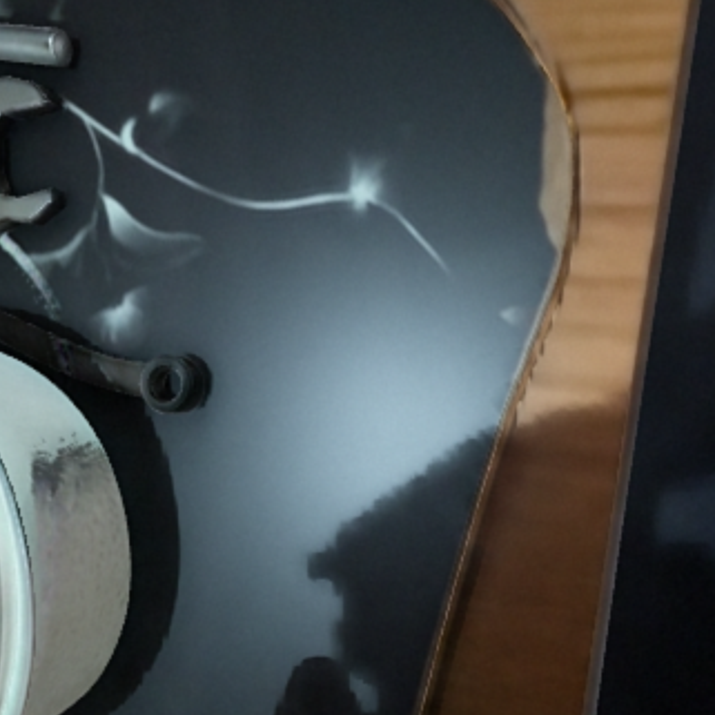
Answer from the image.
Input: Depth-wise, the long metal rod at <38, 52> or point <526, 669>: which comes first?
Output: Point <526, 669> is closer to the camera.
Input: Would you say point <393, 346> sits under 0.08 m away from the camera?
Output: No.
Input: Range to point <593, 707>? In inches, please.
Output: Somewhere near 6.6 in.
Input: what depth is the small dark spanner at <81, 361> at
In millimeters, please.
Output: Roughly 186 mm from the viewpoint.
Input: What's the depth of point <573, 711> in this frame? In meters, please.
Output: 0.161 m, roughly.
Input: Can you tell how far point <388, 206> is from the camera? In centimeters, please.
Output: Depth: 16.8 cm.
